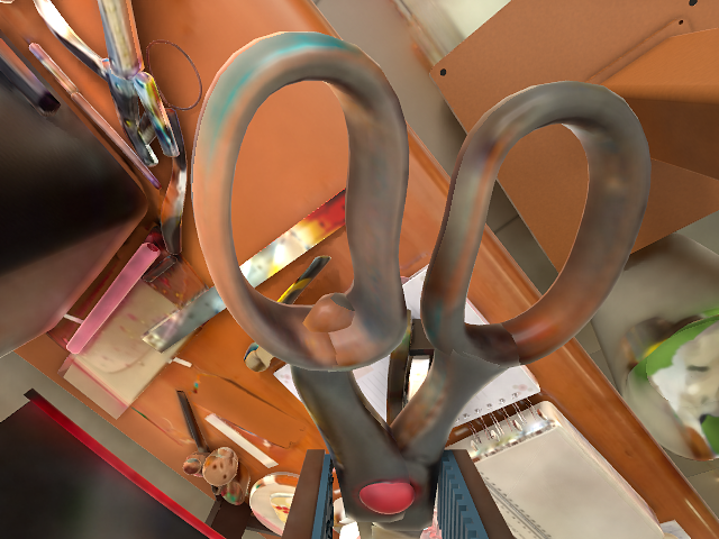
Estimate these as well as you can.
camera-to-white ring bound planner near (490, 401) distance: 358 millimeters.
farther one between the metallic pliers near (123, 26) and pixel (378, 126): The metallic pliers near (123, 26).
the scissors near (315, 337) depth from viewpoint: 89 millimeters.
the long ruler near (328, 221) depth (from camera): 320 millimeters.
pixel (599, 472) camera range: 360 millimeters.
